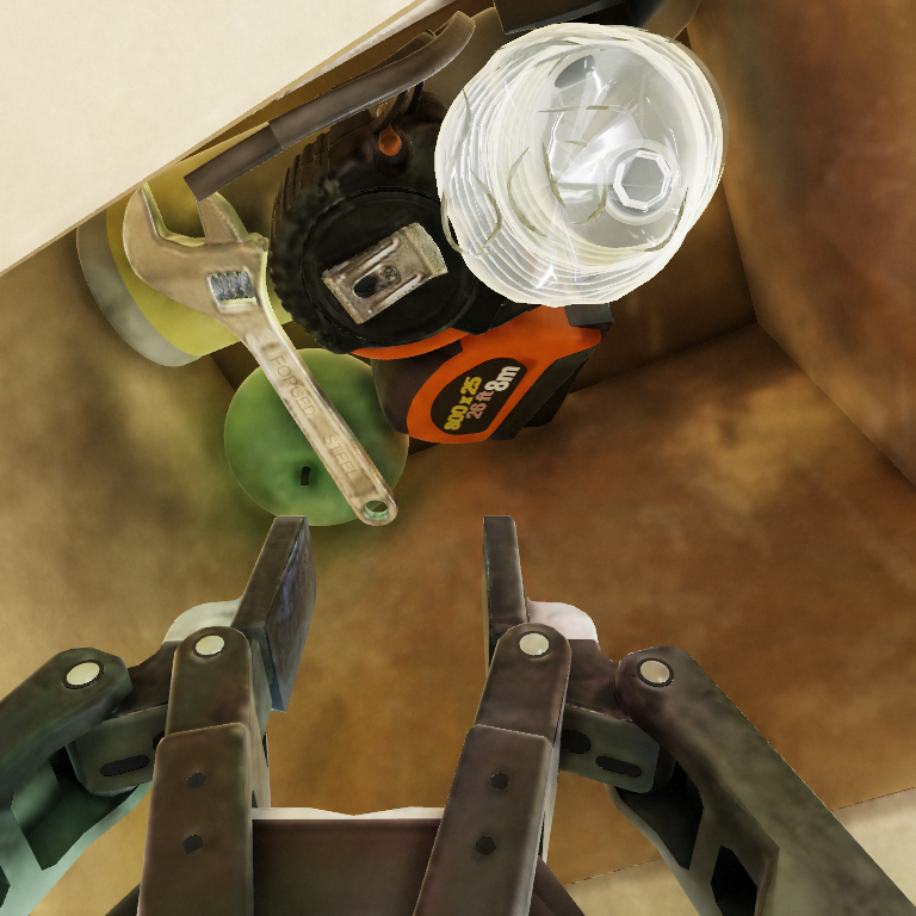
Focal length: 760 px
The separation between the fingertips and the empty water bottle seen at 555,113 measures 98 mm.
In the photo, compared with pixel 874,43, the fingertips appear lower.
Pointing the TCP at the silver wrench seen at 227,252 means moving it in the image up.
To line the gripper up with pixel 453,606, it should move 12 mm right and 71 mm down.
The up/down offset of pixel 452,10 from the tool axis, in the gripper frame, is 108 mm up.
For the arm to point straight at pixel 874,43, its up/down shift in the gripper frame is 98 mm up.
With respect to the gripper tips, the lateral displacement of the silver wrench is 59 mm left.
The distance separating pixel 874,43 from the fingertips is 141 mm.
